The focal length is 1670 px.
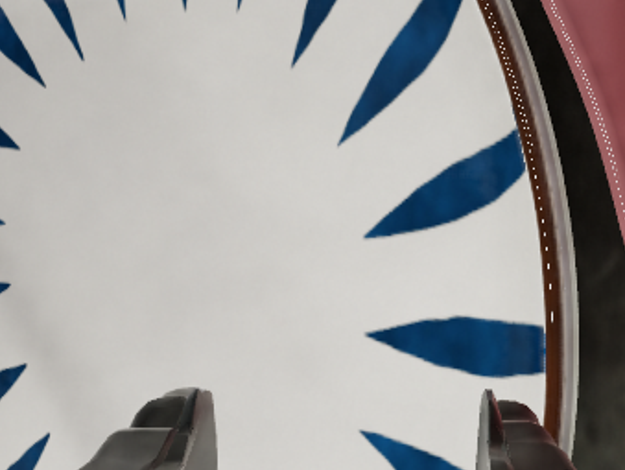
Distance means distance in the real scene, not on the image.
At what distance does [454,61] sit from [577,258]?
3.4 cm

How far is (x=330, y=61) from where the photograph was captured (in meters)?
0.267

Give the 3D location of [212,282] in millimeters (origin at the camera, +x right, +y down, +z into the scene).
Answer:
(-18, 8, 295)

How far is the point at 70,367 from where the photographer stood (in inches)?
12.98

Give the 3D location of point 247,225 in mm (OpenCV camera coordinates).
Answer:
(-11, -2, 286)

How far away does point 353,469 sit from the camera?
27.0cm

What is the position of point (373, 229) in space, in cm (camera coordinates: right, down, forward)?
(1.0, -0.1, 26.3)

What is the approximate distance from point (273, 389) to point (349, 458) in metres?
0.021

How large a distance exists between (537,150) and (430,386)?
0.163 ft

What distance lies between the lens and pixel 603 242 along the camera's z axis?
240mm

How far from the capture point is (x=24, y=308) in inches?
13.40

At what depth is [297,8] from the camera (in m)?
0.272

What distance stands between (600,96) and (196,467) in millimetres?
92

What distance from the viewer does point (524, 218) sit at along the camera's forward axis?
0.236 m

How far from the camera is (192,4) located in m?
0.293

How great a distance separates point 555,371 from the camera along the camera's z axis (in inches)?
8.70
